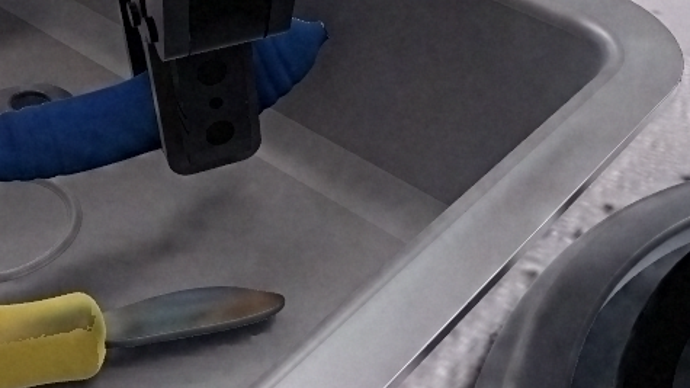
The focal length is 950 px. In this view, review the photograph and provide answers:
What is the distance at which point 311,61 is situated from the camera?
227mm

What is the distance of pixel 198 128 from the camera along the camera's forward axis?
20.6cm

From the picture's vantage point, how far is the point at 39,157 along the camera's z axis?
21.9 cm

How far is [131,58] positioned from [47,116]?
0.079ft

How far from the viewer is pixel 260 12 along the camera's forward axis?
0.174 meters

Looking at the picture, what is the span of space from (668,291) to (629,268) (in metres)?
0.012

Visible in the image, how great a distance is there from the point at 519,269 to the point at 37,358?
4.06 inches

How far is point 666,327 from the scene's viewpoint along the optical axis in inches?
4.34

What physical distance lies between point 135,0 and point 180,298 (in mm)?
67

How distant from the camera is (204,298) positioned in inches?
8.50

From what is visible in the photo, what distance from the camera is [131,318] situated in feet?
0.683

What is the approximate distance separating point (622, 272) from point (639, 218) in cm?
1.2

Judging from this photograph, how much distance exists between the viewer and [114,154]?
22.4 cm

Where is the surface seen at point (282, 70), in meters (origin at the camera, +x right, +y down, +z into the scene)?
(-0.015, -0.029, 0.224)

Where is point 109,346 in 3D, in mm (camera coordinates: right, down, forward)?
(-48, 31, 202)

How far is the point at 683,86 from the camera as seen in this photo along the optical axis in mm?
183

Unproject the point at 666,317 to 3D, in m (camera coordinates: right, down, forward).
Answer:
(0.038, 0.014, 0.111)
